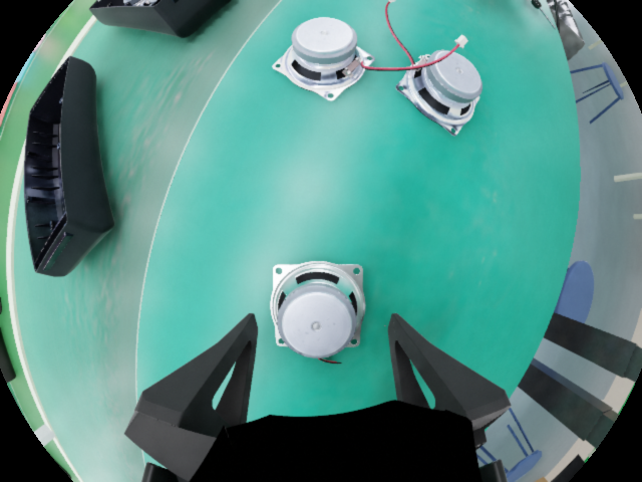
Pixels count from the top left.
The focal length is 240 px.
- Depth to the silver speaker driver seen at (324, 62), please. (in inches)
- 5.1 in.
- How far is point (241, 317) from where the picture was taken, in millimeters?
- 164 mm.
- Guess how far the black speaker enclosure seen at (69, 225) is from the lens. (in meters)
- 0.102 m.
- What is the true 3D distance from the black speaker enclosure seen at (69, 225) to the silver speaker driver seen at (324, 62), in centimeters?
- 21.5 cm.
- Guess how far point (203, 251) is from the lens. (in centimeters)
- 16.2 cm.
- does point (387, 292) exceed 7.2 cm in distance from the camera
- Yes.
